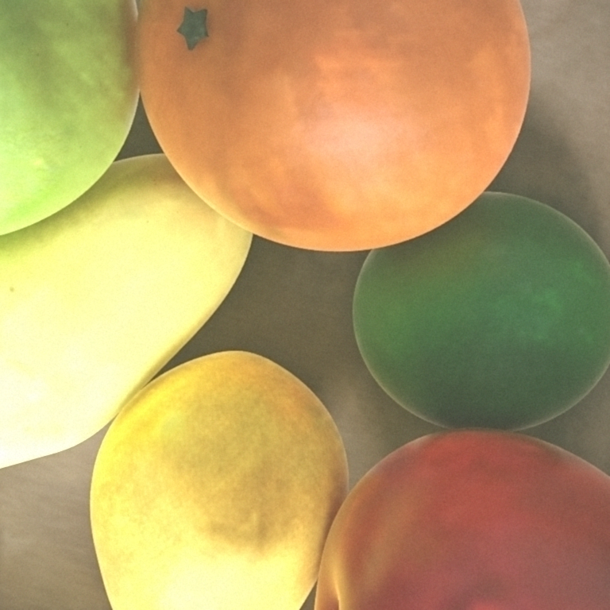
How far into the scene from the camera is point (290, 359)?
0.702 ft

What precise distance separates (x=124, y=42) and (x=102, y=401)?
0.252 feet

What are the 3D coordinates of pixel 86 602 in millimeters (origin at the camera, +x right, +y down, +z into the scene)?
(-62, 85, 205)

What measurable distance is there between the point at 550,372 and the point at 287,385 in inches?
2.35

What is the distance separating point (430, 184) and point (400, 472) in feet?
0.185

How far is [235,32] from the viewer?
111 millimetres

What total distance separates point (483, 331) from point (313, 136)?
0.056m

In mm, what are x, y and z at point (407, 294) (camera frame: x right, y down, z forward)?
(22, -2, 151)

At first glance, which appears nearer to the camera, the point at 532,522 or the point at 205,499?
the point at 532,522

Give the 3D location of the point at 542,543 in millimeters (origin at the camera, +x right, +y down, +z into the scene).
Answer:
(38, 38, 115)

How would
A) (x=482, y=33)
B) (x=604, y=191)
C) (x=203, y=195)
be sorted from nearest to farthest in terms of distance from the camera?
(x=482, y=33) → (x=203, y=195) → (x=604, y=191)

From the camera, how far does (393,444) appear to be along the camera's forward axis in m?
0.209

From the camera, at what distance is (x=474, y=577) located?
11.4 centimetres

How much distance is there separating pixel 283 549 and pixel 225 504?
1.6cm

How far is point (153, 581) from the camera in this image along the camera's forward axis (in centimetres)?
15.1

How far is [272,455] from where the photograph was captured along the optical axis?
6.09 inches

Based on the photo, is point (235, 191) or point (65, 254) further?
point (65, 254)

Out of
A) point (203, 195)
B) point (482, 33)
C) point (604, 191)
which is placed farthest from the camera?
point (604, 191)

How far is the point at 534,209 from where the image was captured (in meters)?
0.156

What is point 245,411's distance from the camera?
160 millimetres

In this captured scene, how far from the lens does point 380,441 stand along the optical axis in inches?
8.28
